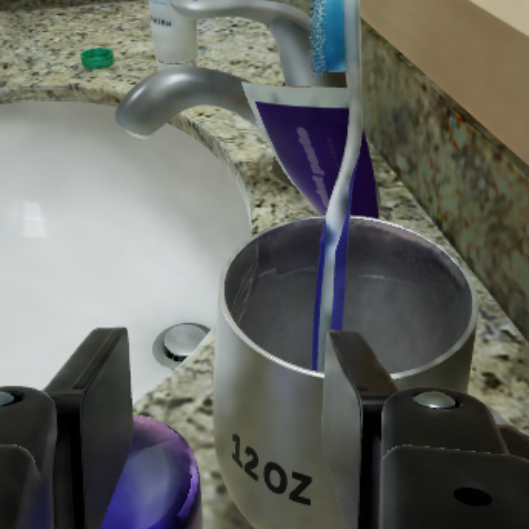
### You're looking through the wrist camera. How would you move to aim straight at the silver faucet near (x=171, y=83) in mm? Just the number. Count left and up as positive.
(+40, +87)

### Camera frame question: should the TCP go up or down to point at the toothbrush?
up

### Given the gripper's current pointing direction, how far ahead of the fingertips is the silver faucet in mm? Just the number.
304

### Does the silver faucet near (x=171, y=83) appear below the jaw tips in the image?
no

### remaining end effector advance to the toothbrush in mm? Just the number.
103

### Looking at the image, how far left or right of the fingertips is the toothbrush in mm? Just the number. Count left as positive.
-33

